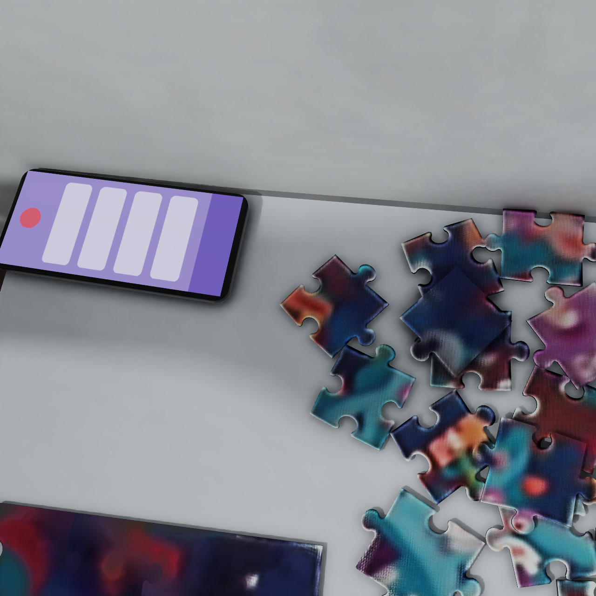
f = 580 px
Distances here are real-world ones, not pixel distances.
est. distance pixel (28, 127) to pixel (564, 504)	36.1 centimeters
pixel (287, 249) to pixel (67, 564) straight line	21.5 centimeters
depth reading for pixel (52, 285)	36.5 centimeters
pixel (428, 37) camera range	22.8 centimeters
